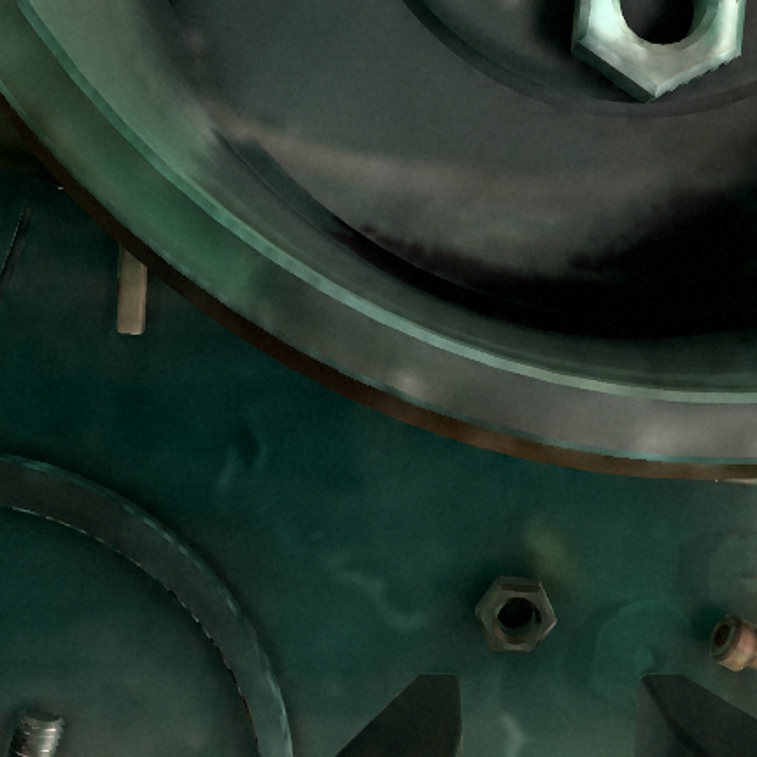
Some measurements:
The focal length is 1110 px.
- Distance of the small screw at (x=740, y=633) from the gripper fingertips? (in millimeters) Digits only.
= 38
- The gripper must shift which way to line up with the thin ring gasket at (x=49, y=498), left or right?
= left
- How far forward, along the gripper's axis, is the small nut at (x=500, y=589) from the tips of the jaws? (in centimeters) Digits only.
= 3.0
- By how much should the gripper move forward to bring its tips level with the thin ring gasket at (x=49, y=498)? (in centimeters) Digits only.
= 3.3
